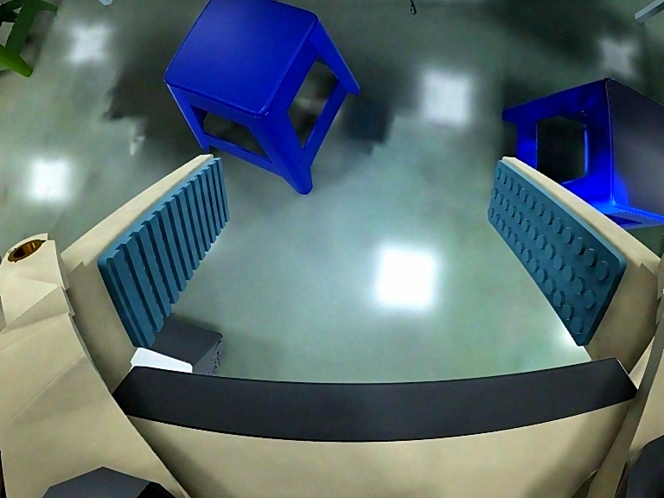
Roughly how far is the spot at pixel (494, 359) from the spot at pixel (328, 311) in the actual scene?
The distance is about 601 millimetres.
Estimate depth: the spot at pixel (86, 384).
The depth is 18 millimetres.
What's the distance from my viewpoint to the spot at pixel (398, 4)?
Looks like 941 millimetres.
depth from camera for the spot at pixel (494, 359)
About 1034 millimetres from the camera.
Less than 1800 millimetres from the camera: is that where the spot at pixel (103, 194) is? True or false?
true
please estimate depth for the spot at pixel (394, 17)
I'd say 946 millimetres.
At what distance from the camera does the spot at pixel (314, 334) appear?
Somewhere near 1037 millimetres.
